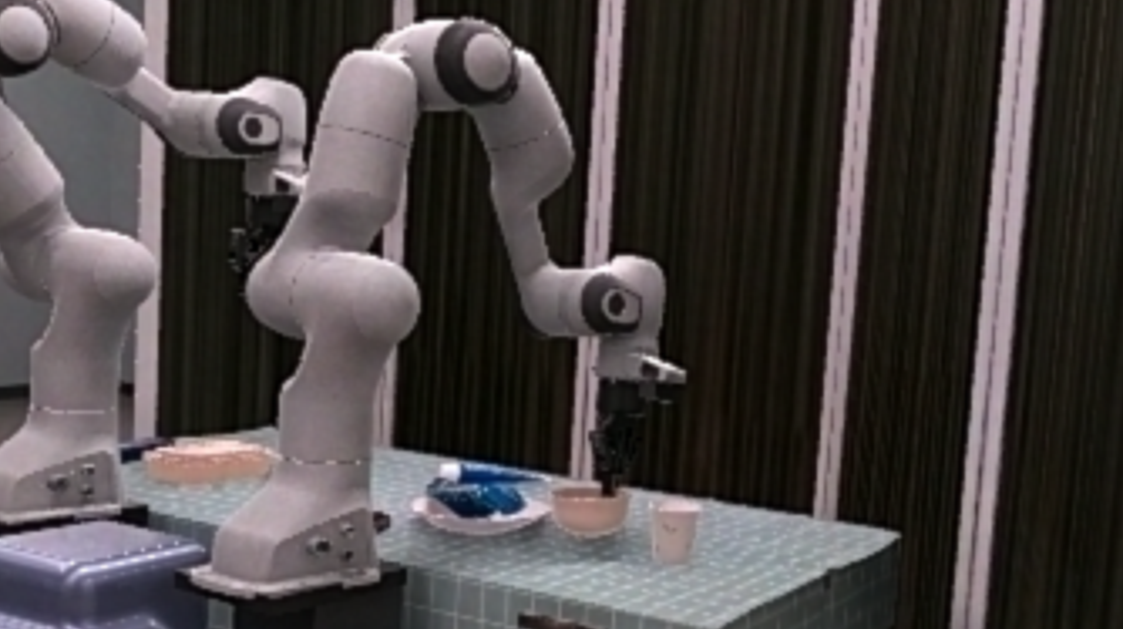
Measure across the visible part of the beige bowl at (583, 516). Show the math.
Physical size ≈ 10.8 cm
Edges: (551, 511), (628, 511)
Apparent size = 628 − 551 = 77 px
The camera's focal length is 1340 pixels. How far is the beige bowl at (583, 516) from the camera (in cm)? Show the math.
Distance = focal length × physical size / apparent size = 1340 × 10.8 / 77 = 187.9 cm
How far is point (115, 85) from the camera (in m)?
1.857
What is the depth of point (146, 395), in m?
3.099
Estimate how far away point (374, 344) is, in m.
1.543
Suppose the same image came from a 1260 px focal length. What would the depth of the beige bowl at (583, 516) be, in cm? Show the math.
Distance = focal length × physical size / apparent size = 1260 × 10.8 / 77 = 176.7 cm
